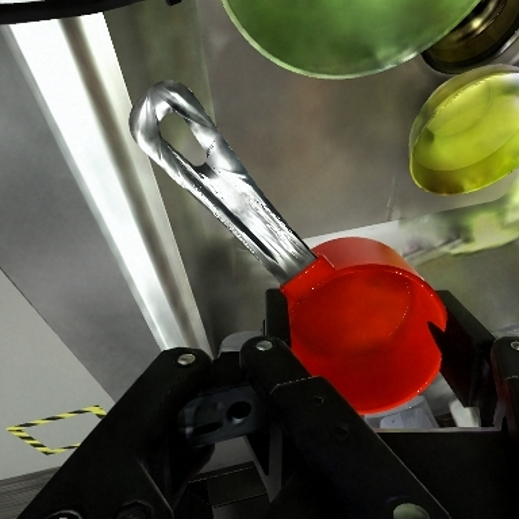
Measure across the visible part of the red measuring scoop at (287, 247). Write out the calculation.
Physical size: about 12.5 cm
Opposite edges: (139, 98), (426, 386)
Size in the image = sqrt((426 - 139)^2 + (386 - 98)^2) = 407 px
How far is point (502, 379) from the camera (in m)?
0.107
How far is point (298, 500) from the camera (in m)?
0.077
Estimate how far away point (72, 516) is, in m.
0.070
